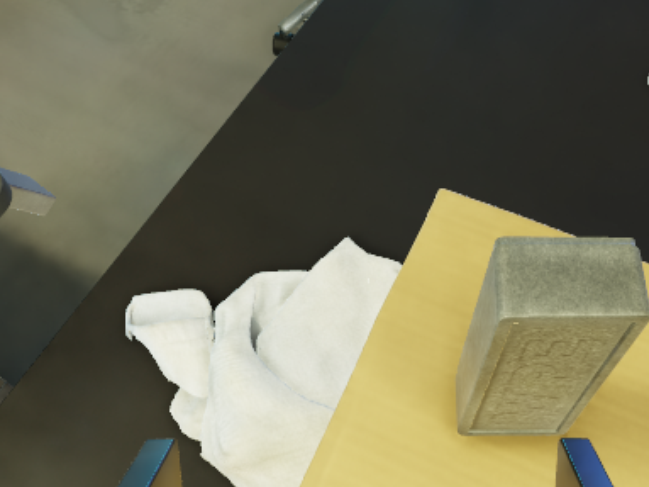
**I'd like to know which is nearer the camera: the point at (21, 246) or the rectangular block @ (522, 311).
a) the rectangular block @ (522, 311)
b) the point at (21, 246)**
a

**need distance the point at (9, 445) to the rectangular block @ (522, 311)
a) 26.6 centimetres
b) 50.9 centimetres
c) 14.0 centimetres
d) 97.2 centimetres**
b

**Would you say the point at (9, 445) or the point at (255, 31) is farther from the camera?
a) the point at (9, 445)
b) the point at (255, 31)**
b

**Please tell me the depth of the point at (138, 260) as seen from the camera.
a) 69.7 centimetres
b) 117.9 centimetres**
a

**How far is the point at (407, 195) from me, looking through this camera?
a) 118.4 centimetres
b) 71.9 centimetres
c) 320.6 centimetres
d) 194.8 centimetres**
b

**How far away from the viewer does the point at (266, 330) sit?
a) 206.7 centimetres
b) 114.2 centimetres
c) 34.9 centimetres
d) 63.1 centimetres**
d

